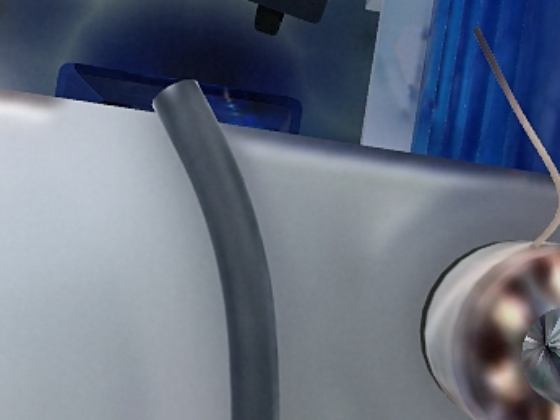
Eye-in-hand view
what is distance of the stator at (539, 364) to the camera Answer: approx. 3.0 inches
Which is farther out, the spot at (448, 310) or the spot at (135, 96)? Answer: the spot at (135, 96)
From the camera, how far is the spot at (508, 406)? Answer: approx. 2.7 inches
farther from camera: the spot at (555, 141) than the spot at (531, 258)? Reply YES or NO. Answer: YES
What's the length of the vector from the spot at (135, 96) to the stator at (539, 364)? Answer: approx. 33.4 inches
